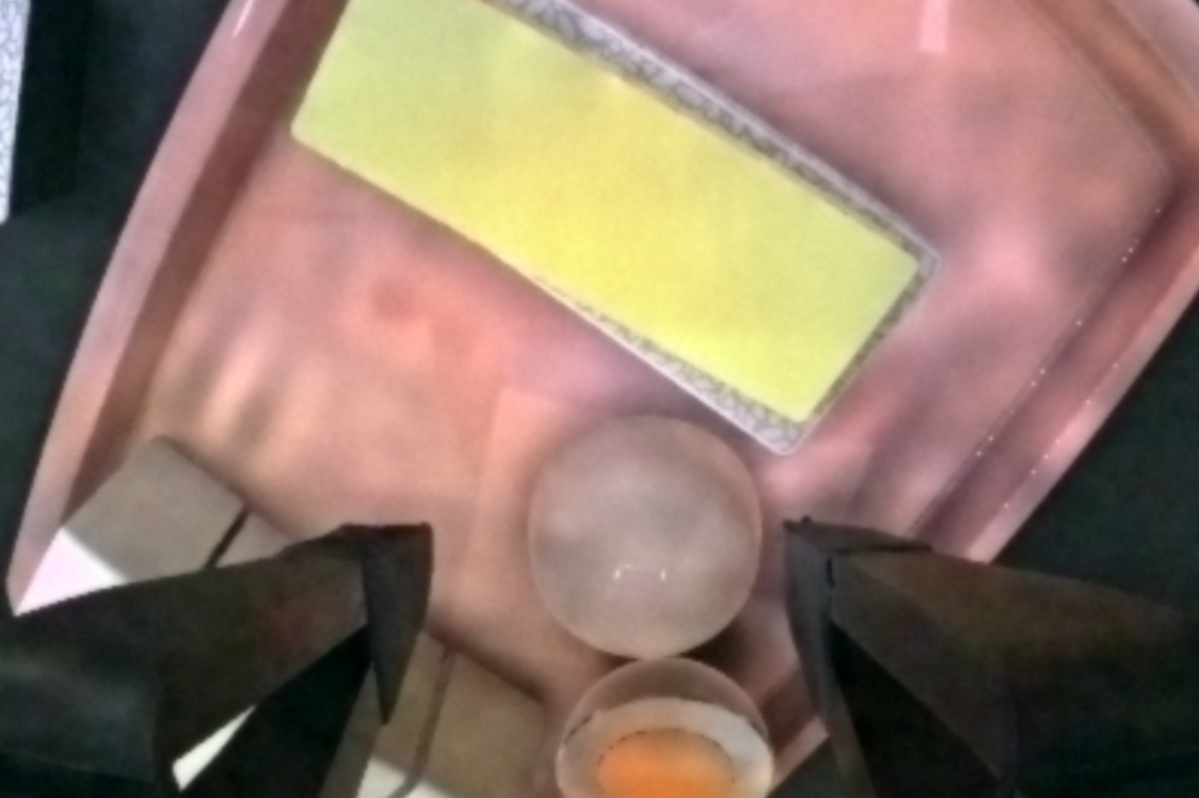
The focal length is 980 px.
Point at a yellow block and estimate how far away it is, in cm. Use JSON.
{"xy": [663, 256], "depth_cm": 11.6}
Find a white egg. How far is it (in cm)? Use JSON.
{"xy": [648, 538], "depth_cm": 13.8}
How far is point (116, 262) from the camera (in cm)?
14.3
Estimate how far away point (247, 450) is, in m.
0.16
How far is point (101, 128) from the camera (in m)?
0.15
